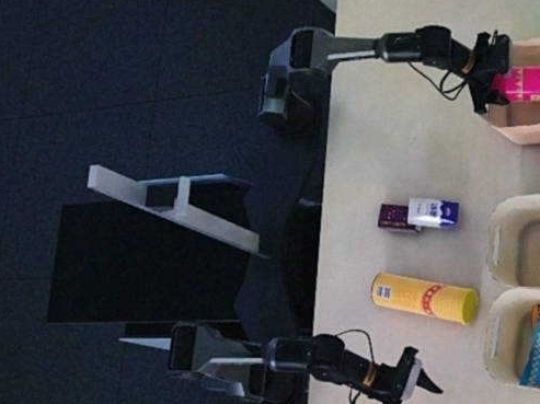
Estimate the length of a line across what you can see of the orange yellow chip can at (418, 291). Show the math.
Real span ~ 6.5 cm
Endpoints: (414, 311), (421, 280)
Span in pixels = sqrt((421 - 414)**2 + (311 - 280)**2) = 32 px
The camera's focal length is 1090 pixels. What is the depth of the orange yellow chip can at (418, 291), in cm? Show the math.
Depth = focal length * real span / span in pixels = 1090 * 6.5 / 32 = 221.4 cm
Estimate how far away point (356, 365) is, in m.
1.851
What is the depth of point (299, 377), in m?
2.288
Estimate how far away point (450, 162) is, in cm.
230.4
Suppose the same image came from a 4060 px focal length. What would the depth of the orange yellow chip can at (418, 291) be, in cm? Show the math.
Depth = focal length * real span / span in pixels = 4060 * 6.5 / 32 = 824.7 cm
